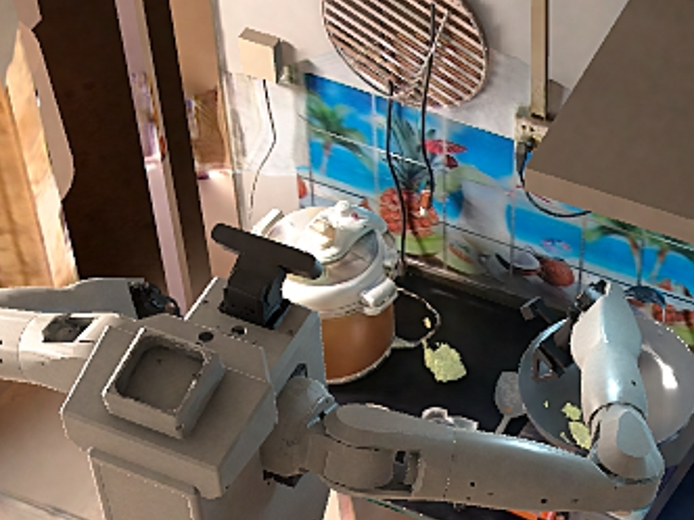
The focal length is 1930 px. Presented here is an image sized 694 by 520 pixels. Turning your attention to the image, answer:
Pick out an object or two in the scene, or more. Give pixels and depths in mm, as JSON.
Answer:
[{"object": "round slatted rack", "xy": [446, 84], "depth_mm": 3627}]

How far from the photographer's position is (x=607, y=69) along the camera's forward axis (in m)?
3.121

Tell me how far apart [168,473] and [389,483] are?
0.381 meters

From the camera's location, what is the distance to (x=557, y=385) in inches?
143.30

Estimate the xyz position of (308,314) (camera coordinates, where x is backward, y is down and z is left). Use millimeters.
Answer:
(-2975, 83, 59)

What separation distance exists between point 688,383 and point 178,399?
3.881 ft

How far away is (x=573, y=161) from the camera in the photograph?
9.781 feet

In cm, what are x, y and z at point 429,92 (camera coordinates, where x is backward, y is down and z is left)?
(-366.5, -31.4, -15.6)

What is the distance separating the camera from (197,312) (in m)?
2.990

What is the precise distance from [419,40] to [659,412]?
2.695 ft

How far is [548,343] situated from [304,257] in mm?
666

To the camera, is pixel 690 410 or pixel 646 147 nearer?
pixel 646 147

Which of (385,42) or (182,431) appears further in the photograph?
(385,42)

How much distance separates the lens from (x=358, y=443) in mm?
2877

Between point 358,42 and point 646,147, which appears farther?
point 358,42

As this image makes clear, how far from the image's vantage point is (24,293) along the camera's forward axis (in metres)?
3.428

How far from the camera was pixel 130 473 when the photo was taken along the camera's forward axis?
2803 millimetres

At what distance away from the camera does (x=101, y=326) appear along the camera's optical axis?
3069 mm
